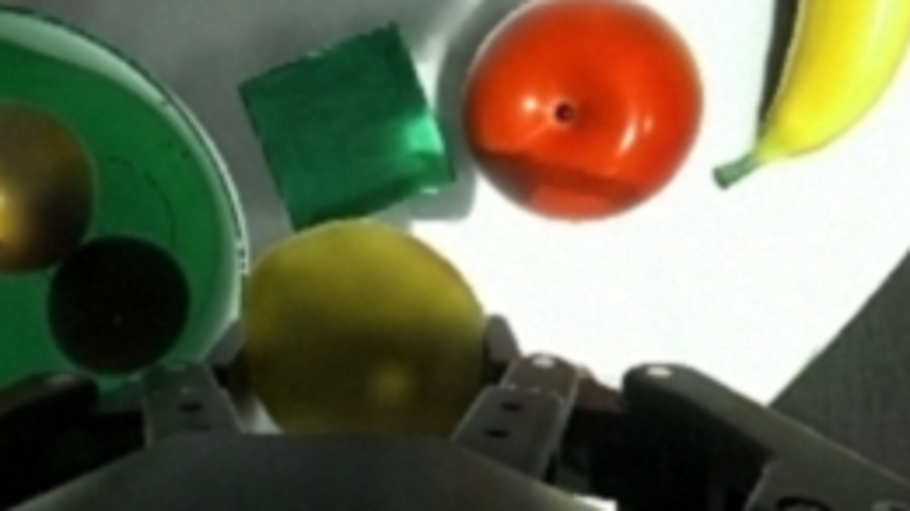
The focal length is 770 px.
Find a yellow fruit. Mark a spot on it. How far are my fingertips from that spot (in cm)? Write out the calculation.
Where the fingertips would meet: at (371, 357), depth ~ 18.4 cm
Yellow fruit: at (26, 190), depth ~ 24.6 cm
Forward = object depth - fingertip depth = 24.6 - 18.4 = 6.2 cm
Right of the fingertips ~ -11.2 cm
Down from the fingertips ~ -4.4 cm
Total distance = sqrt(forward**2 + right**2 + down**2) = sqrt(6.2**2 + (-11.2)**2 + (-4.4)**2) = 13.5 cm
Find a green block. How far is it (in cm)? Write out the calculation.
Position in the image: (316, 113)
Edge pixels: (316, 52), (380, 212)
Apparent size = sqrt((380 - 316)**2 + (212 - 52)**2) = 172 px
Actual size ~ 5.4 cm
Depth = focal length * actual size / apparent size = 770 * 5.4 / 172 = 24.2 cm
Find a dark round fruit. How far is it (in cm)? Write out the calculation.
Position in the image: (131, 299)
Edge pixels: (46, 306), (192, 306)
Apparent size = 192 - 46 = 146 px
Actual size ~ 4.8 cm
Depth = focal length * actual size / apparent size = 770 * 4.8 / 146 = 25.3 cm
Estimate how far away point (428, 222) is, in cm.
30.2
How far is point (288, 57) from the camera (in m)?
0.29
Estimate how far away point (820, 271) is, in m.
0.30
